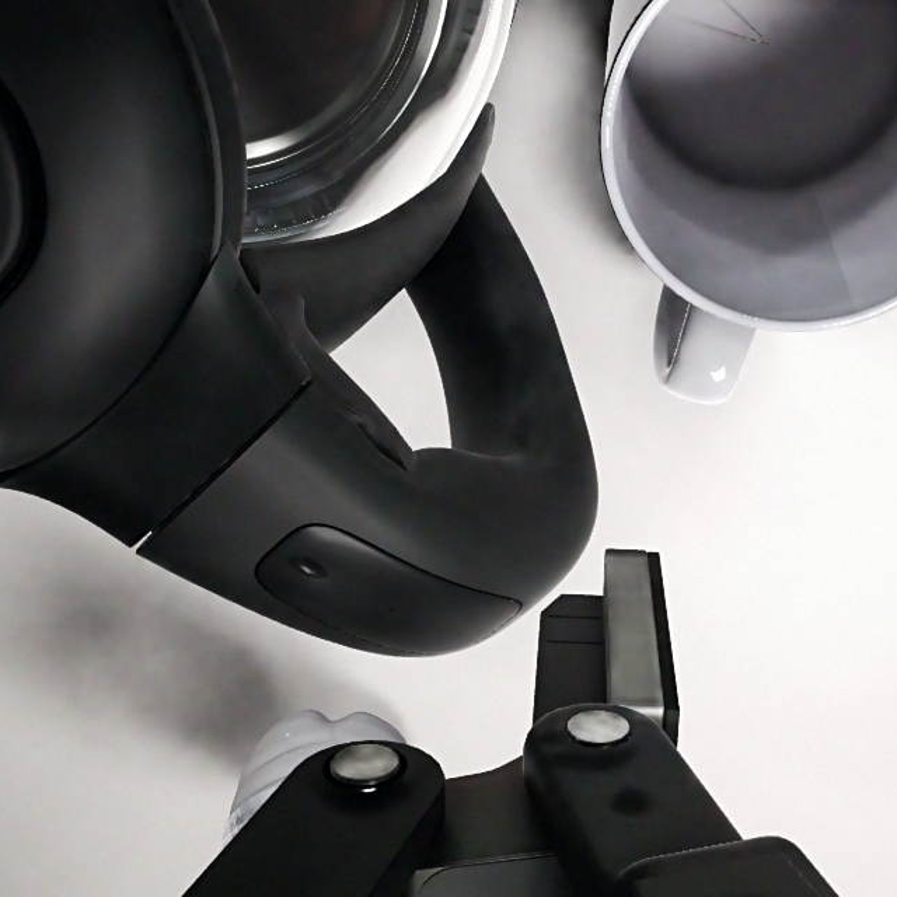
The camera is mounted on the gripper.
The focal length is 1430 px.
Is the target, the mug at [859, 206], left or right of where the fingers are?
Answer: right
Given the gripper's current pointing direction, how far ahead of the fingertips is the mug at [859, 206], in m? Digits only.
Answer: 0.218
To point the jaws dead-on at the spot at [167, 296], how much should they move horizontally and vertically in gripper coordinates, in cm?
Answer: 8.8 left and 3.1 up
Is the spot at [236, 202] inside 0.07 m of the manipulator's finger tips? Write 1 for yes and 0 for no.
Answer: 0
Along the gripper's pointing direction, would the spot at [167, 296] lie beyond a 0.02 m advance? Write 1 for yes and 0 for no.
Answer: 1
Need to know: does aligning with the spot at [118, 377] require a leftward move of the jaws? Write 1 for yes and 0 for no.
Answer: 1
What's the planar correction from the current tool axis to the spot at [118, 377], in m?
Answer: 0.096 left and 0.019 up
